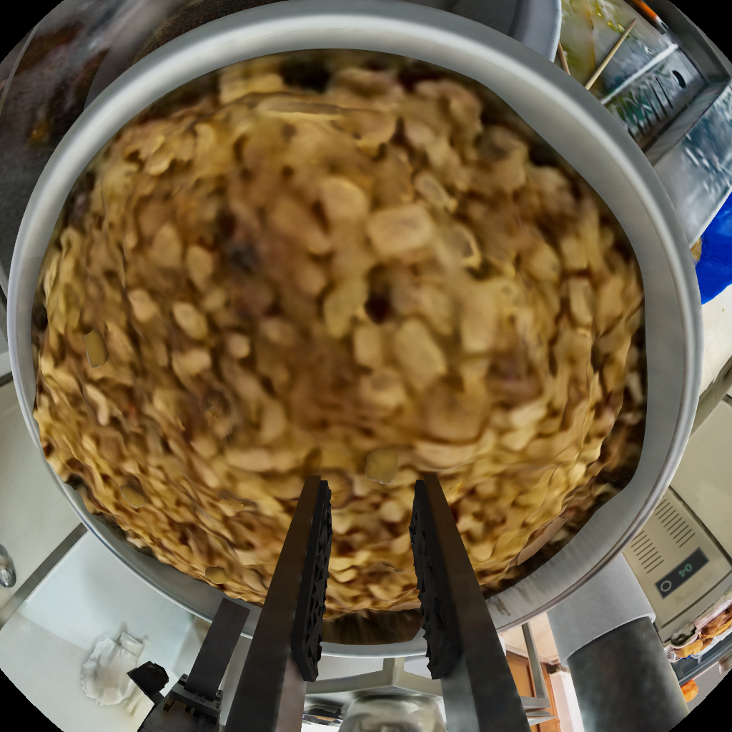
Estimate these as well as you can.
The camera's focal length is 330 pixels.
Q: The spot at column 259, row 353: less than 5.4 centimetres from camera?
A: no
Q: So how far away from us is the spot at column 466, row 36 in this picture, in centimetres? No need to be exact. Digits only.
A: 6
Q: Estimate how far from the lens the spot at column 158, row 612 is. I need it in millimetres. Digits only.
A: 678
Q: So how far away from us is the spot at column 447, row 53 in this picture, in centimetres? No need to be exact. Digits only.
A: 6
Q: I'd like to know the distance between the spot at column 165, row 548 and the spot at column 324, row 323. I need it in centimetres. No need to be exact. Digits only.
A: 18
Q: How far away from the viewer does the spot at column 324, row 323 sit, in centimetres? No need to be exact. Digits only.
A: 9
